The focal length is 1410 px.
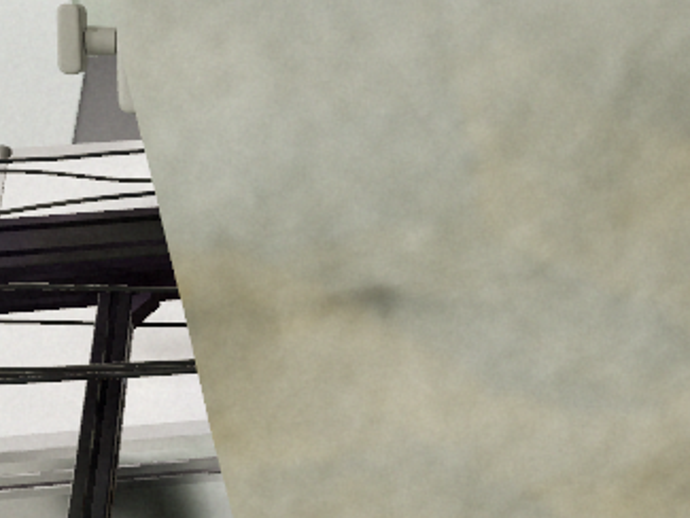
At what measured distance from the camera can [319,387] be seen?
4.7 cm

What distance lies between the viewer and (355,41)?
3.7 cm

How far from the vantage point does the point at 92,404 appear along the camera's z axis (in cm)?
156.6

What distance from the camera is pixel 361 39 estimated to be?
37 mm

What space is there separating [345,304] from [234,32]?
1.2 cm

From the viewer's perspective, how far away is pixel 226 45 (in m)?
0.04

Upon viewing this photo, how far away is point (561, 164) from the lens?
0.131 ft

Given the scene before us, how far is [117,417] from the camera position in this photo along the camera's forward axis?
1546 millimetres

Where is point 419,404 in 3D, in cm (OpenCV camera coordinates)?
(0.3, 0.5, 4.8)

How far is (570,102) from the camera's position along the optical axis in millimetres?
38

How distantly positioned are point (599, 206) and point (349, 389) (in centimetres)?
1.1

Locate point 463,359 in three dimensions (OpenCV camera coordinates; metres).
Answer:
(0.004, 0.003, 0.047)

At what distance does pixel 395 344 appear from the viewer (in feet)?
0.15

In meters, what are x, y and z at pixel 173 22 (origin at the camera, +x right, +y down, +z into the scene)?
(-0.004, -0.006, 0.037)
